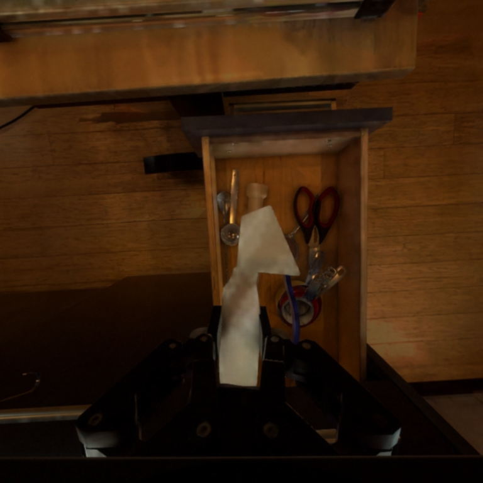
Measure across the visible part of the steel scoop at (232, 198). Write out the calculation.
Real size: about 15.0 cm
Opposite edges: (228, 245), (236, 169)
Size in pixels = sqrt((236 - 228)^2 + (245 - 169)^2) = 76 px
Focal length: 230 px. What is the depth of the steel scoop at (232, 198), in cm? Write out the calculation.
Distance = focal length * real size / size in pixels = 230 * 15.0 / 76 = 45.4 cm
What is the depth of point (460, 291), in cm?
112.2
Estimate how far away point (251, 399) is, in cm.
10.6
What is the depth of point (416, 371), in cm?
116.8
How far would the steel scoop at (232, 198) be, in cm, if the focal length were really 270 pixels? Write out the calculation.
Distance = focal length * real size / size in pixels = 270 * 15.0 / 76 = 53.3 cm
